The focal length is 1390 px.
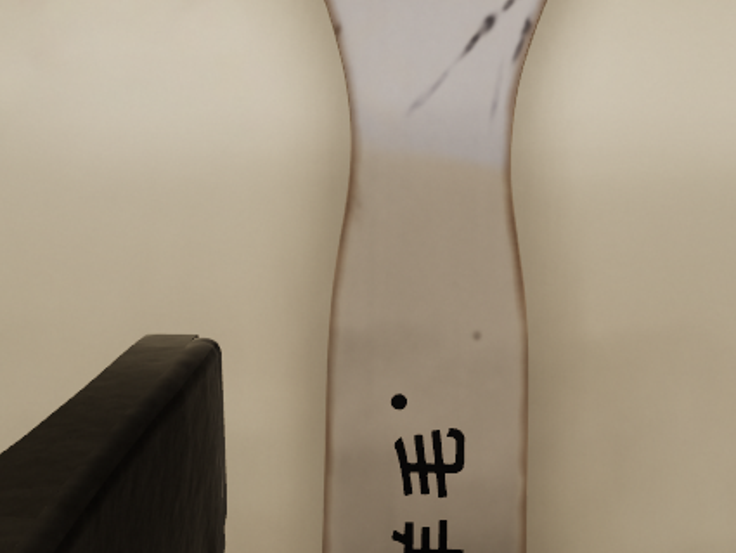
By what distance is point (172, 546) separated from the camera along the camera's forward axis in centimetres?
10.9

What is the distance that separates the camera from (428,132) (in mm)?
153

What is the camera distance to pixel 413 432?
0.511 feet

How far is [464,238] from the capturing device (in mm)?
154

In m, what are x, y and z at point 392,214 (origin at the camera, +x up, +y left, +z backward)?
(0.007, -0.003, -0.154)

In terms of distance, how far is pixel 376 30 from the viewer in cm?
15.3

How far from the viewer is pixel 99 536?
0.303 ft

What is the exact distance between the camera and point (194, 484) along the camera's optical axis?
0.11 metres

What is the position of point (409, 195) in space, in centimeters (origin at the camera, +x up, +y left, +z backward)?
(0.9, -0.5, -15.4)

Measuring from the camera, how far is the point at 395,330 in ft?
0.51

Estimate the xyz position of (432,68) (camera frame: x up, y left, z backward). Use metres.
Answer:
(0.023, -0.007, -0.153)

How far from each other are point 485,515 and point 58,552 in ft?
0.26

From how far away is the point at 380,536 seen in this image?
157mm
